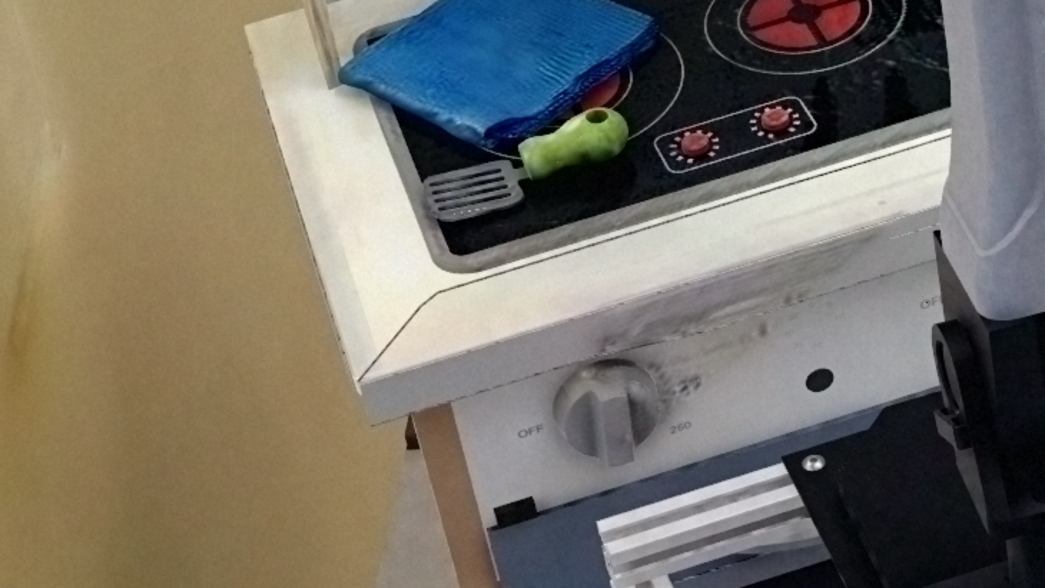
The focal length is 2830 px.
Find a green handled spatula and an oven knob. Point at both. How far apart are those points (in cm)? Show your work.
Green handled spatula: pixel (580, 133), depth ≈ 121.2 cm
Oven knob: pixel (617, 415), depth ≈ 118.5 cm
Difference across the image ≈ 12.2 cm
Depth difference = 121.2 - 118.5 = 2.7 cm
Total distance = √(difference across the image² + depth difference²) = √(12.2² + 2.7²) = 12.5 cm
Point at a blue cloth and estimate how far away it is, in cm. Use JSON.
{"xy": [527, 23], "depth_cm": 130.2}
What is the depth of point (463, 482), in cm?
121.5
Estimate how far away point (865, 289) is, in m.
1.206
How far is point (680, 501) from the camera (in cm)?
108.0
